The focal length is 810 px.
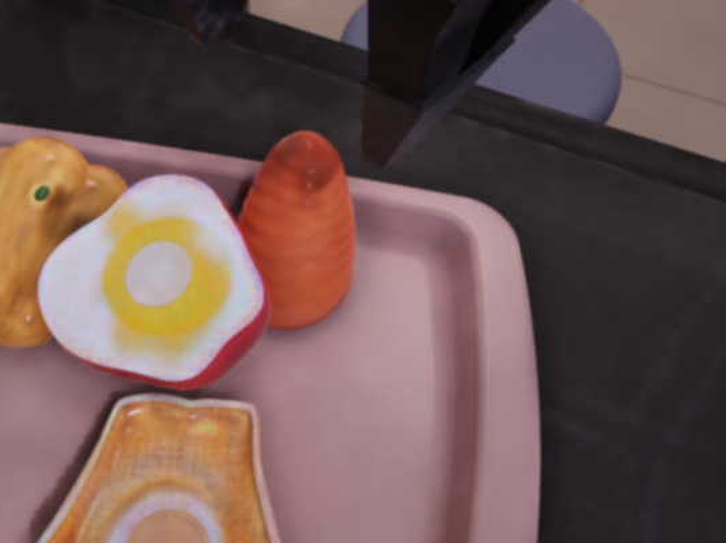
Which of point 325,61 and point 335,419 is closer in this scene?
point 335,419

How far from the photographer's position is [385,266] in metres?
0.23

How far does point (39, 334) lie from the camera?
200 millimetres

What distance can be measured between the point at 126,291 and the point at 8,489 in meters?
0.05

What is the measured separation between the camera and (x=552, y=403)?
212 mm

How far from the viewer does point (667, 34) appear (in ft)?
4.87

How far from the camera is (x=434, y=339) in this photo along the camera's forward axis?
0.710ft

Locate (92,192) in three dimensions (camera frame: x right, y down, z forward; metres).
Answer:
(-0.073, -0.021, 0.211)

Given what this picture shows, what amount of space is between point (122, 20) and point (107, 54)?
0.02m

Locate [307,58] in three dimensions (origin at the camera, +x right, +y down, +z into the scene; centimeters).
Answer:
(-1.9, -7.5, 28.0)

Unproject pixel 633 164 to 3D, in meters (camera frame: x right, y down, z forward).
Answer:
(0.082, -0.034, 0.261)

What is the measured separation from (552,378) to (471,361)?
0.93 inches

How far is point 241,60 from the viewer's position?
277mm

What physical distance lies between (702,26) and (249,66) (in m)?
1.43

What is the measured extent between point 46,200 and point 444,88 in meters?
0.12

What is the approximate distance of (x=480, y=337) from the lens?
207 mm

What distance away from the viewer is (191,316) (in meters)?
0.19

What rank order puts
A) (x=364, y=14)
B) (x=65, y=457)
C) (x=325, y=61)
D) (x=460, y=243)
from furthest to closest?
(x=364, y=14)
(x=325, y=61)
(x=460, y=243)
(x=65, y=457)

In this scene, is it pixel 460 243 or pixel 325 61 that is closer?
pixel 460 243

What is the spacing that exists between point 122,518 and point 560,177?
16.1 centimetres

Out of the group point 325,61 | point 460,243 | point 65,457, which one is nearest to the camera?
point 65,457

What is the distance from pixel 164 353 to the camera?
18.4 centimetres
